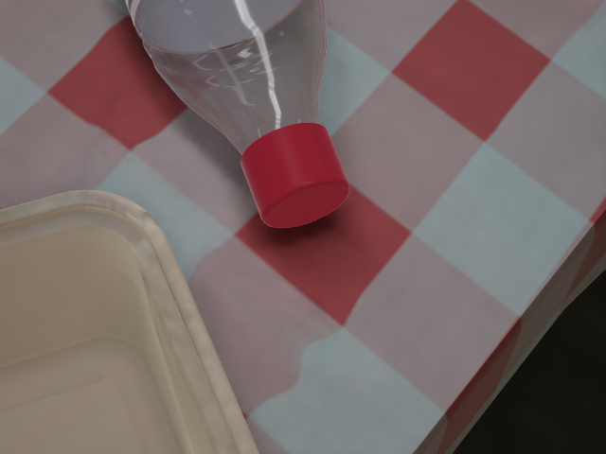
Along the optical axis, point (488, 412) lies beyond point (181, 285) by 787 millimetres.
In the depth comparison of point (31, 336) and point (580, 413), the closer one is point (31, 336).
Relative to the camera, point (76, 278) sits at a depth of 431 millimetres.
